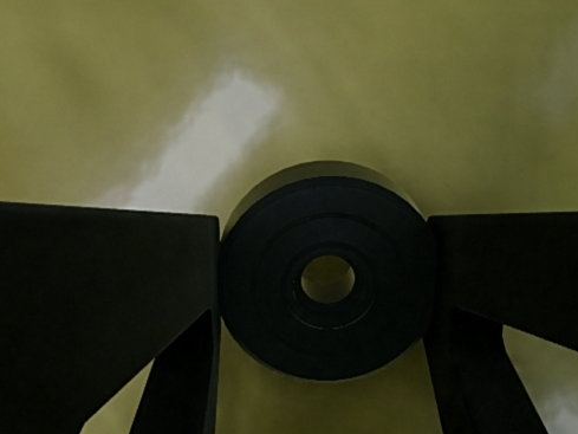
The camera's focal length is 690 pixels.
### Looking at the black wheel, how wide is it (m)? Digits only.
0.026

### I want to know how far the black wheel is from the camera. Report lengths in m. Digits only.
0.084

